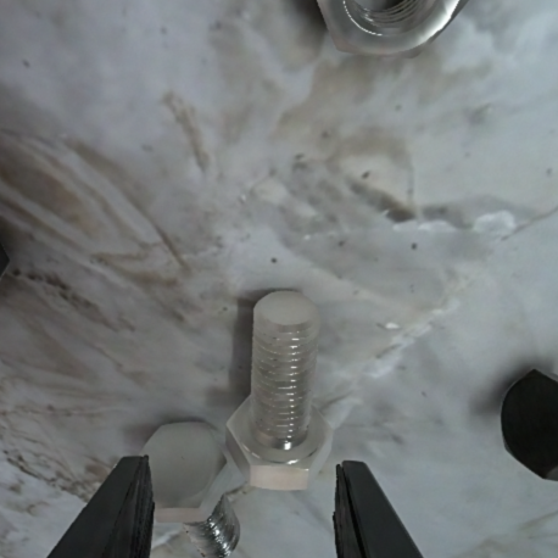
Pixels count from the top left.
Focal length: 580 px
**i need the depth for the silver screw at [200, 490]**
about 158mm

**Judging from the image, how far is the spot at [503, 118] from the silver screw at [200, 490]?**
about 116mm

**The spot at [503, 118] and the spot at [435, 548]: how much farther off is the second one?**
about 108mm

